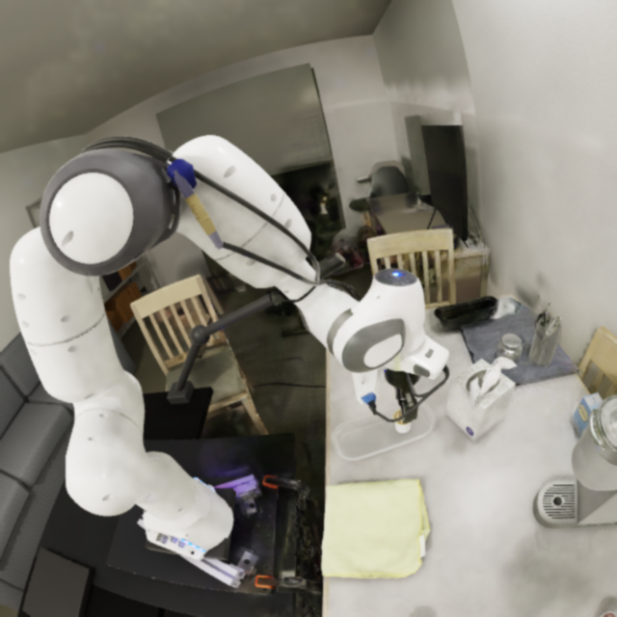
1. From where this photo was taken, how far away is the clear glass jar at <542, 345> (centimeters)?
67.8 cm.
2. what depth is the yellow towel at <364, 518> at
Give it in centimeters.
Maybe 52.0 cm.
3. Depth of the black tray at <464, 314> minus depth of the clear tray at <346, 435> (centimeters)?
The black tray at <464, 314> is 17.1 cm farther back.
4. Would you say pixel <468, 520> lies more than 20 cm from where the camera is? (Y/N)
Y
5. Give me the range from the camera to the drip grille at <540, 500>. Give it in centimeters.
Roughly 41.0 cm from the viewpoint.
